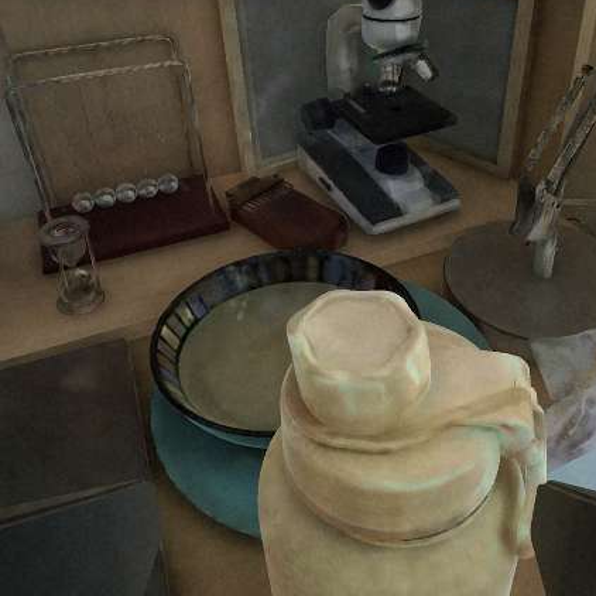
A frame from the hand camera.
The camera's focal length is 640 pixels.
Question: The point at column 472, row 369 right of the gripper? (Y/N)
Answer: Y.

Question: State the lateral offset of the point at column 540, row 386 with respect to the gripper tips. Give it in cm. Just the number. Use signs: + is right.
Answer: 14.5

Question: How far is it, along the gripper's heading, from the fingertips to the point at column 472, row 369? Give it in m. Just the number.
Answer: 0.082

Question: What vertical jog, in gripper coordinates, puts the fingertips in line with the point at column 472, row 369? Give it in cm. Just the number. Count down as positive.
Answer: 3.9

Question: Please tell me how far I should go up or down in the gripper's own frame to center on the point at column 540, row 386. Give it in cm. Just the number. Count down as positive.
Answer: 25.3

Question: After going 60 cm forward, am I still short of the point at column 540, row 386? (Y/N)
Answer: N.

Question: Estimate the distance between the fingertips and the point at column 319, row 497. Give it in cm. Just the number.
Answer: 8.6

